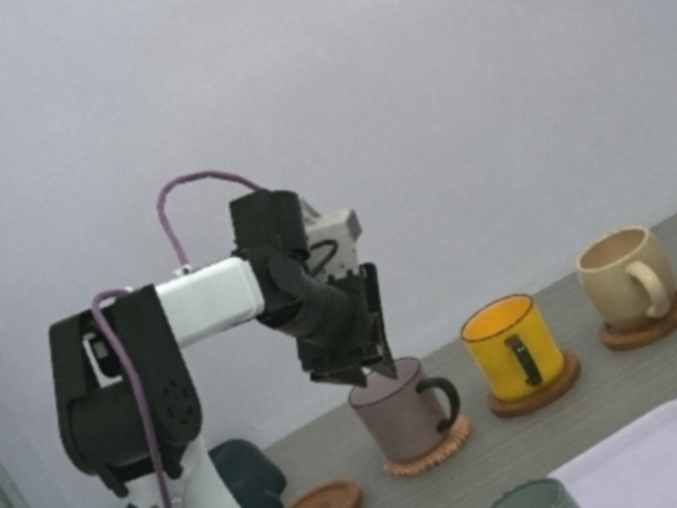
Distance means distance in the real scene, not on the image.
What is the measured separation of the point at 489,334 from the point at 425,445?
5.78 inches

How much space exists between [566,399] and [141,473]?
2.202 feet

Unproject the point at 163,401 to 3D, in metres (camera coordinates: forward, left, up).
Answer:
(1.483, 0.132, -0.110)

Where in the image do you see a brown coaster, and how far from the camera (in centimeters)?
[669,325], 206.9 centimeters

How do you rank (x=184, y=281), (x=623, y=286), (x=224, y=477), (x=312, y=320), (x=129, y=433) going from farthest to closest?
(x=224, y=477) → (x=623, y=286) → (x=312, y=320) → (x=184, y=281) → (x=129, y=433)

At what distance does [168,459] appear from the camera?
1491 millimetres

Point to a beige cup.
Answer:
(617,268)

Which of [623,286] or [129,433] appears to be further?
[623,286]

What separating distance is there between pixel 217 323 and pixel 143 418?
18.8 centimetres

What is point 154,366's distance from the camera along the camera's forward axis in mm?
1489

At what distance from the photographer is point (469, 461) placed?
205.3 cm

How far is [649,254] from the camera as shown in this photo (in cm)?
206.8

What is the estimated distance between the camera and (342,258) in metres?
1.876

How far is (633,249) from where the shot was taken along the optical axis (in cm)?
214.2

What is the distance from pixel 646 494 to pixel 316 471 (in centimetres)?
51.9

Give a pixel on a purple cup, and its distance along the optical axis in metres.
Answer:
(388, 403), 2.065 metres

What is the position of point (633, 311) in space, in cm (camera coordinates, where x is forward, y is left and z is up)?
(207.4, -31.1, -6.0)

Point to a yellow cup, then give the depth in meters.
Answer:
(522, 360), 2.029 meters

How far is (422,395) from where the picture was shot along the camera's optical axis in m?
2.080

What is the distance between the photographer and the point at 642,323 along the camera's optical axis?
2.090m

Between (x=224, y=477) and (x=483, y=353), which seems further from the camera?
(x=224, y=477)
